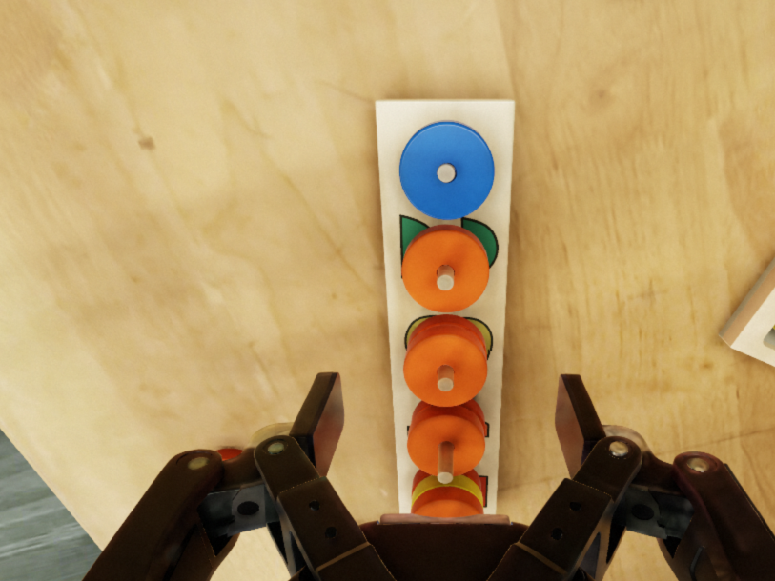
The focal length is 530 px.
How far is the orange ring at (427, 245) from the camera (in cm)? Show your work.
Actual size ≈ 3.7 cm
Edge pixels: (445, 223), (445, 312)
Size in the image = 312 - 223 = 89 px
Distance = focal length · actual size / size in the image = 530 · 3.7 / 89 = 22.0 cm
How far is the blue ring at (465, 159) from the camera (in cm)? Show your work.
Actual size ≈ 3.7 cm
Edge pixels: (447, 120), (447, 219)
Size in the image = 219 - 120 = 99 px
Distance = focal length · actual size / size in the image = 530 · 3.7 / 99 = 19.8 cm
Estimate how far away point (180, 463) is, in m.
0.132
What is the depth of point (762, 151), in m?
0.221
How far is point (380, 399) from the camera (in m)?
0.273
